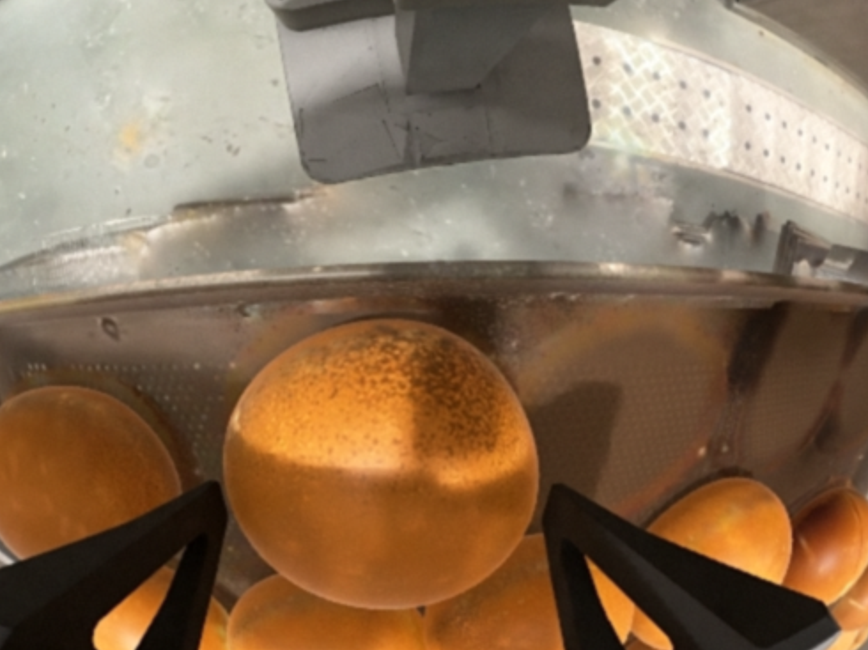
Depth-wise, along the approach, the spot at [169, 294] lies in front of the fingers by 1 inch.
Checking the spot at [259, 353] against the spot at [727, 275], the one nearer my gripper is the spot at [259, 353].
With respect to the fingers, the spot at [169, 294] is located on the left.
In my own camera frame, to point at the spot at [169, 294] I have to go up.
